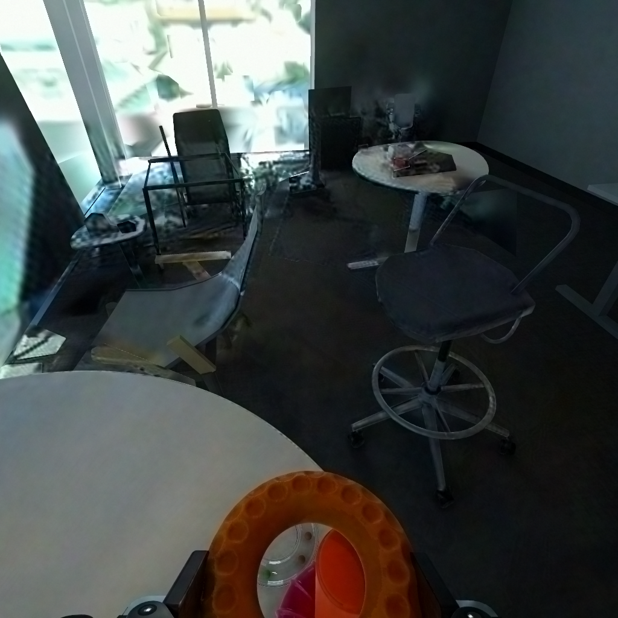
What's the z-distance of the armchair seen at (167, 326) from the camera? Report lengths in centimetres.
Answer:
168.6 cm
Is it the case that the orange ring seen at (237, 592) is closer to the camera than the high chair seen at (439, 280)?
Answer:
Yes
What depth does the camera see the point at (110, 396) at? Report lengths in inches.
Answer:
20.4 in
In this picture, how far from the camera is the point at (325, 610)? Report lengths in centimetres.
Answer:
19.2 cm
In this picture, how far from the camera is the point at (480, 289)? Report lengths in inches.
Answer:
51.0 in
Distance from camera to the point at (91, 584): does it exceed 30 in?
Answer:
No
